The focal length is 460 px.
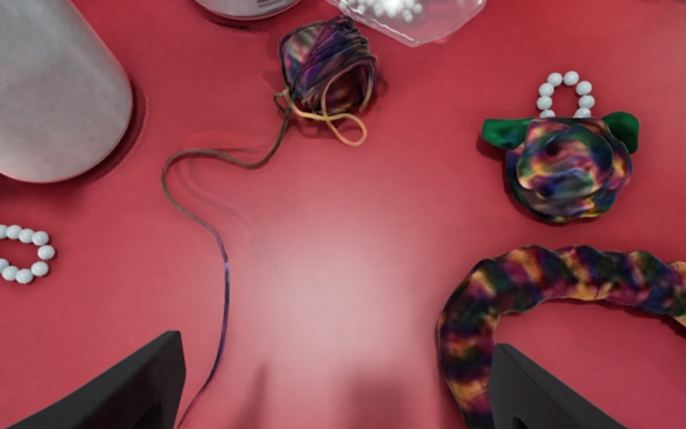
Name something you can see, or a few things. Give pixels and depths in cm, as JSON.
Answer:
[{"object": "multicoloured yarn ring", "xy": [467, 339], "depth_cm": 18.8}]

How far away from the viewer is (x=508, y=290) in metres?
0.192

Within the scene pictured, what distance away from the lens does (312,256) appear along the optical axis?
0.719 feet

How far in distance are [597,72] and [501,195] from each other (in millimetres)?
88

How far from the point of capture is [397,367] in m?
0.206

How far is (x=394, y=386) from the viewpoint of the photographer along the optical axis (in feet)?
0.668

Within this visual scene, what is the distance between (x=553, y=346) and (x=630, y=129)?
0.104m

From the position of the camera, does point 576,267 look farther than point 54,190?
No

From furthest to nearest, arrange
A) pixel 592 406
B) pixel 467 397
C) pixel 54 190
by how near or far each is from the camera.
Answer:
pixel 54 190
pixel 467 397
pixel 592 406

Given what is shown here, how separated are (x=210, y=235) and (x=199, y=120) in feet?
0.207

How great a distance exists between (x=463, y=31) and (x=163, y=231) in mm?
191

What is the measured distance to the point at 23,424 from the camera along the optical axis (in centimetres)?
6.5

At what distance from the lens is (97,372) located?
205 mm

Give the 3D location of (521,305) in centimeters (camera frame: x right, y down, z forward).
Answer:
(7.3, 3.7, 19.5)

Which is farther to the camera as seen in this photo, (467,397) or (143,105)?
(143,105)

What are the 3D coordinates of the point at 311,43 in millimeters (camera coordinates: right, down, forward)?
(-15, -78, 208)

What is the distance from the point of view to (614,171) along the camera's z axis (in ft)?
0.682

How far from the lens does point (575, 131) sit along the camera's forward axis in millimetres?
203
